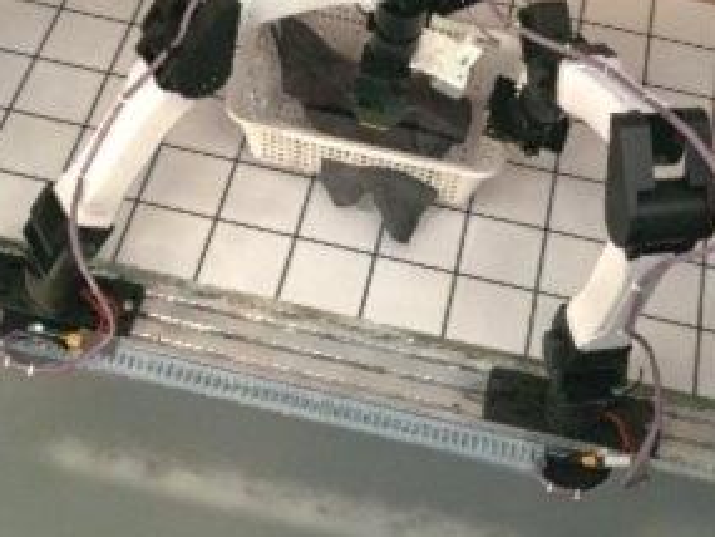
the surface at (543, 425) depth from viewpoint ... 1.7 m
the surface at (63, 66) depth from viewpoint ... 2.0 m
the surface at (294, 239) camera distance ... 1.8 m
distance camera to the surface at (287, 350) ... 1.8 m
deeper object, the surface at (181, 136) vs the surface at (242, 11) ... the surface at (181, 136)
